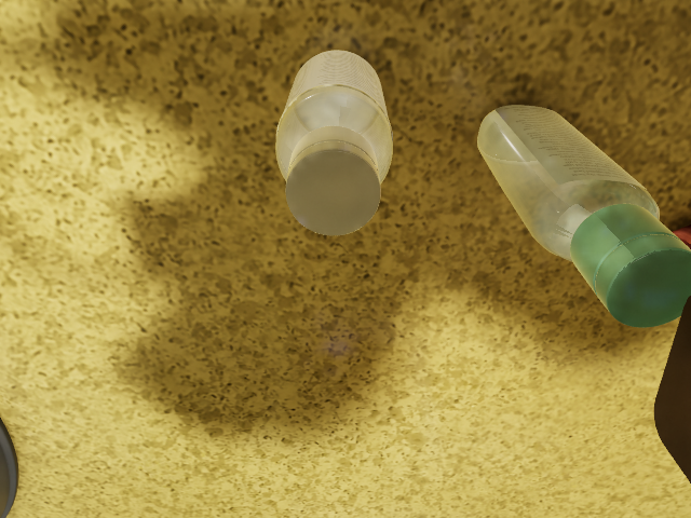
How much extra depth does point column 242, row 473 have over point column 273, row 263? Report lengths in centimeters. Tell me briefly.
Depth difference is 7.9 centimetres.
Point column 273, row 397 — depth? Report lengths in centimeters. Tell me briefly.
That's 30.4 centimetres.
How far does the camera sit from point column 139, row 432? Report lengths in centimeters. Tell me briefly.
31.8 centimetres.
